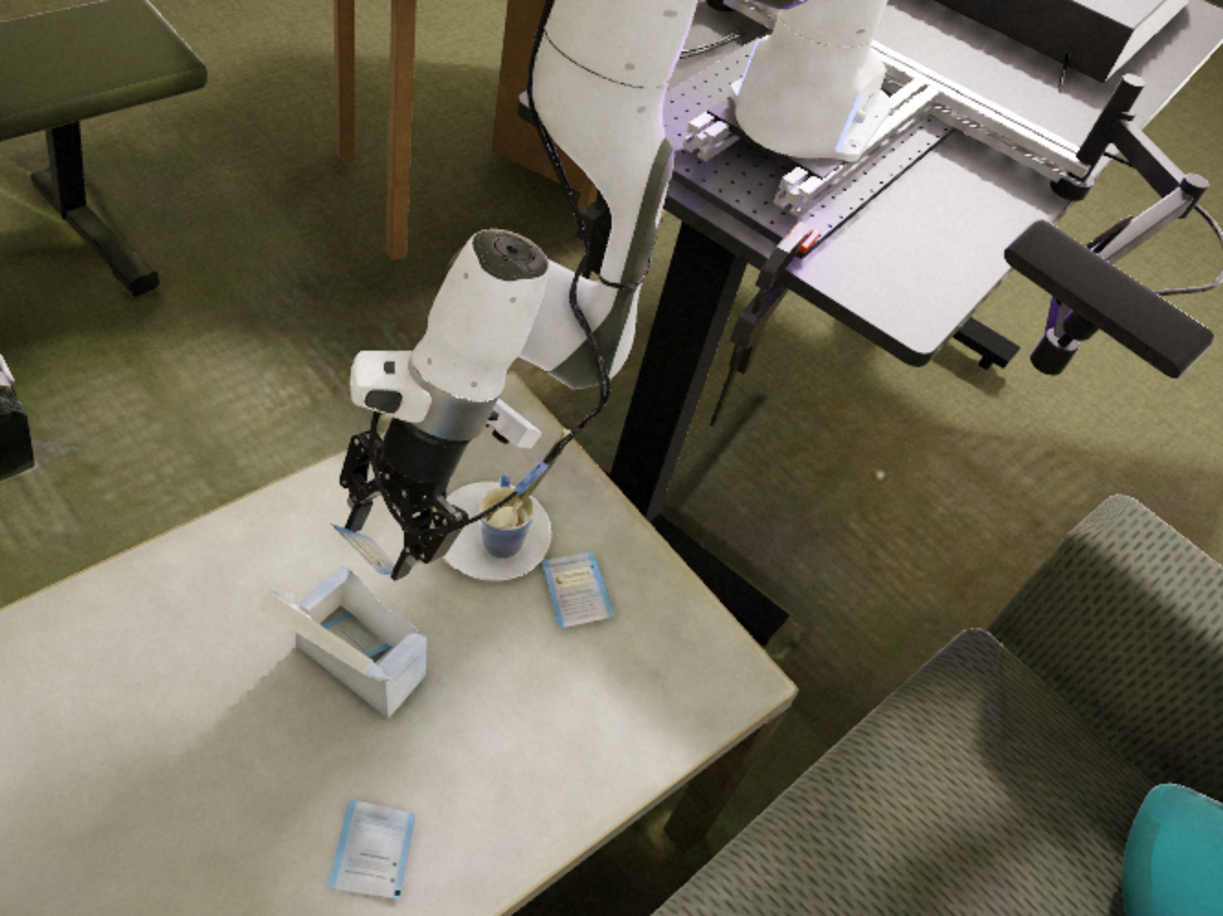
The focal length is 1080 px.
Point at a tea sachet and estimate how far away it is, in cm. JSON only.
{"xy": [375, 841], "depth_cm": 103.4}
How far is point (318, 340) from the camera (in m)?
2.086
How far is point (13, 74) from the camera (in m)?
1.761
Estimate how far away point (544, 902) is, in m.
1.457
